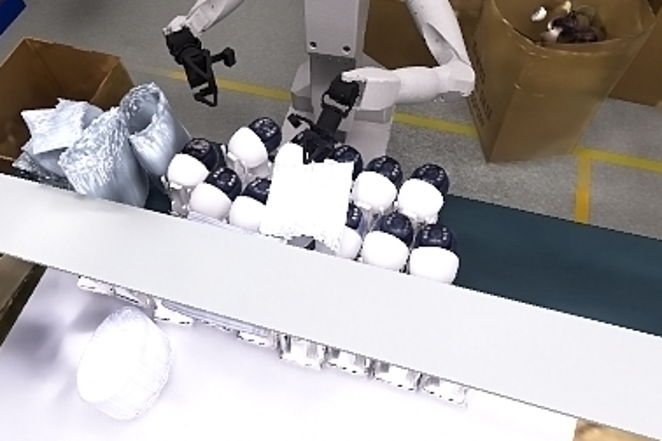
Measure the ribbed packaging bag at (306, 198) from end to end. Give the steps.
Real span ≈ 20.1 cm
Endpoints: (269, 190), (346, 207)
Span in the image = √((346 − 269)² + (207 − 190)²) = 79 px
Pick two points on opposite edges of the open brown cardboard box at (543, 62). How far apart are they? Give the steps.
Real span ≈ 64.5 cm
Endpoints: (478, 19), (603, 102)
Span in the image = √((603 − 478)² + (102 − 19)²) = 150 px
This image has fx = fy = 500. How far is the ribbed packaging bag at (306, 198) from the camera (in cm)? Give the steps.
Depth = focal length × real span ÷ span in the image = 500 × 20.1 ÷ 79 = 127.2 cm
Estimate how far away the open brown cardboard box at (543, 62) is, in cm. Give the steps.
Depth = focal length × real span ÷ span in the image = 500 × 64.5 ÷ 150 = 215.0 cm
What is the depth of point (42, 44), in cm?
206.5
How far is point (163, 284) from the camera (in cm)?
88.8
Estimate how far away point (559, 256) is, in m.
1.354
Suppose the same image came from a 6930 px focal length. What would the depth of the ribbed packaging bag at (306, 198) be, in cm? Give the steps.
Depth = focal length × real span ÷ span in the image = 6930 × 20.1 ÷ 79 = 1763.2 cm
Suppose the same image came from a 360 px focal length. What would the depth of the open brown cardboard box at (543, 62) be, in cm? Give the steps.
Depth = focal length × real span ÷ span in the image = 360 × 64.5 ÷ 150 = 154.8 cm
